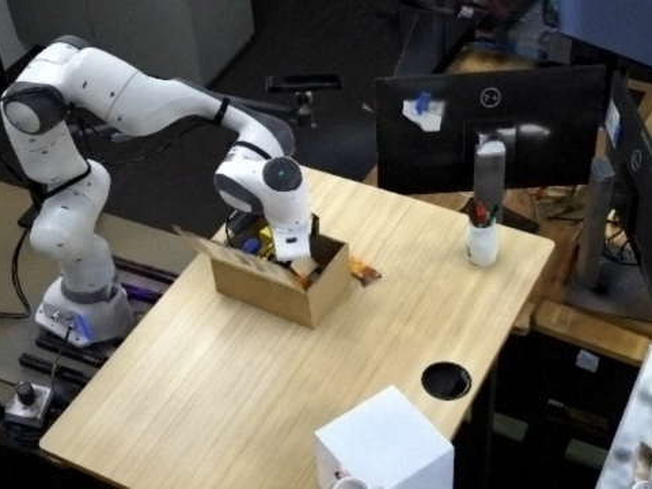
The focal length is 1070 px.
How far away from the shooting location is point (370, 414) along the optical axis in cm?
176.8

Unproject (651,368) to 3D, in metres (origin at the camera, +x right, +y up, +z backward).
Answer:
(0.630, -0.241, -2.062)

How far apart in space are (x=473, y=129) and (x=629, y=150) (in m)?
0.35

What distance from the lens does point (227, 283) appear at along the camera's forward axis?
85.57 inches

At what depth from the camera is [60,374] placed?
233.7 centimetres

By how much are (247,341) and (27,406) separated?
0.49m

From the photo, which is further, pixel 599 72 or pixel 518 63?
pixel 518 63

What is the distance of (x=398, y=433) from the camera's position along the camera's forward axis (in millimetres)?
1737

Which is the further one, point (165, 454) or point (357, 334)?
point (357, 334)

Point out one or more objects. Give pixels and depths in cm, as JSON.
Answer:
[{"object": "monitor", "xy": [640, 170], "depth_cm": 228.9}, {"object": "white jar", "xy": [481, 239], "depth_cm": 217.5}, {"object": "stop button box", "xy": [30, 402], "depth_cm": 220.6}]

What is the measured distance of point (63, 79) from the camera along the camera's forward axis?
6.260 ft

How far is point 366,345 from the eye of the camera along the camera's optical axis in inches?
82.29

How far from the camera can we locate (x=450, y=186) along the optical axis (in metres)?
2.62

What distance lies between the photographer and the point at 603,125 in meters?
3.00

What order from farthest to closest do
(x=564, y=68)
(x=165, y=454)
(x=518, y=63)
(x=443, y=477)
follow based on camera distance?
(x=518, y=63), (x=564, y=68), (x=165, y=454), (x=443, y=477)

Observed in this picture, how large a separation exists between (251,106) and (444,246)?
2.131 ft

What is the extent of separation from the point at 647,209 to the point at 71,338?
1291 mm

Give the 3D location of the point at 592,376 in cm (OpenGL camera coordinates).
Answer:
(82.5, -40.9, -329.3)
